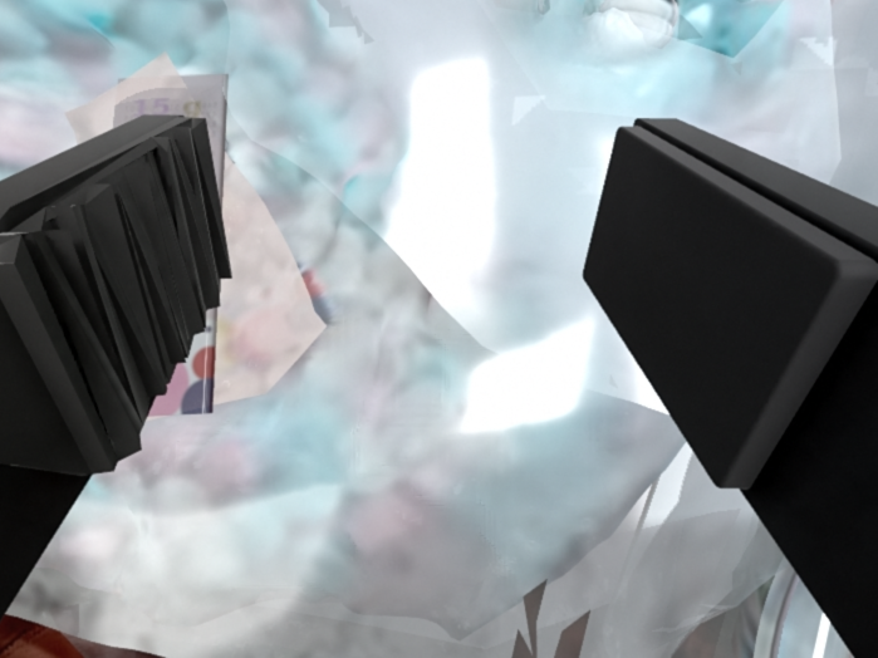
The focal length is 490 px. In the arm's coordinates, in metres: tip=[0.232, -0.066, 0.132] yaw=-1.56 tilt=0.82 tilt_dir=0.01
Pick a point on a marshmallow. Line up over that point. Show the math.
Marshmallow: pixel (651, 10)
Where the gripper would land: (402, 327)
Gap right in the image ≈ 0.083 m
Gap up in the image ≈ 0.100 m
Image right, in the arm's axes = (cos(yaw), sin(yaw)) = (cos(-1.56), sin(-1.56)) = (0.011, -1.000)
Image up, in the arm's axes = (-sin(yaw), cos(yaw)) = (1.000, 0.011)
Move = gap right * image right + gap up * image up = 0.083 * (0.011, -1.000) + 0.100 * (1.000, 0.011) = (0.101, -0.082) m
Goal = tip + move = (0.232, -0.066) + (0.101, -0.082) = (0.333, -0.148) m
Distance to move = sqrt(0.101^2 + (-0.082)^2) = 0.130 m
Already lined up (within 0.02 m)? 0.130 >= 0.02, so no
